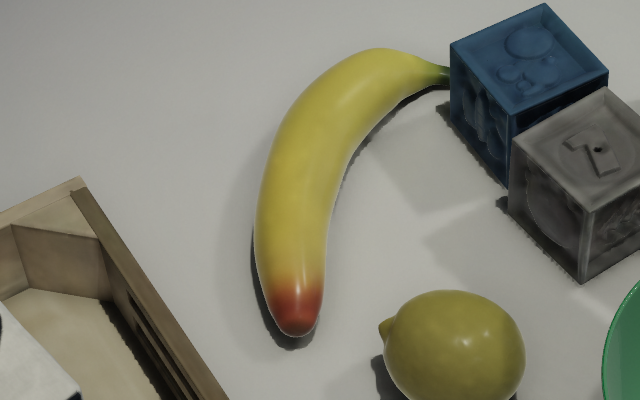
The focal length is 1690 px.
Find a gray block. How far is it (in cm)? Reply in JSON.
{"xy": [591, 166], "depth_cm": 74.9}
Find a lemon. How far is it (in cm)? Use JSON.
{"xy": [429, 348], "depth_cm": 69.5}
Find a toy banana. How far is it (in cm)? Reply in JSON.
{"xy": [343, 112], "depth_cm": 80.0}
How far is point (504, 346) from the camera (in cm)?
69.7
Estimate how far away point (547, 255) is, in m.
0.78
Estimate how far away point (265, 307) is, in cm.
77.2
